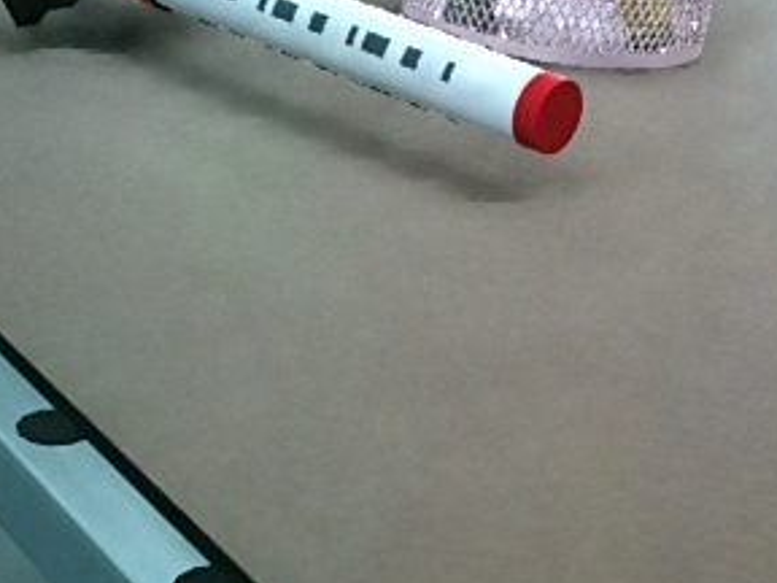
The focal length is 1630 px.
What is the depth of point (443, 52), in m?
0.298
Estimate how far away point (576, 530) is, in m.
0.189
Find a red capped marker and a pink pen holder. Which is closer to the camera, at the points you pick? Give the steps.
Red capped marker: at (527, 95), depth: about 28.7 cm
Pink pen holder: at (540, 41), depth: about 40.5 cm
Compare the depths: 28.7 < 40.5
Closer to the camera: red capped marker
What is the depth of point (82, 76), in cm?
32.6
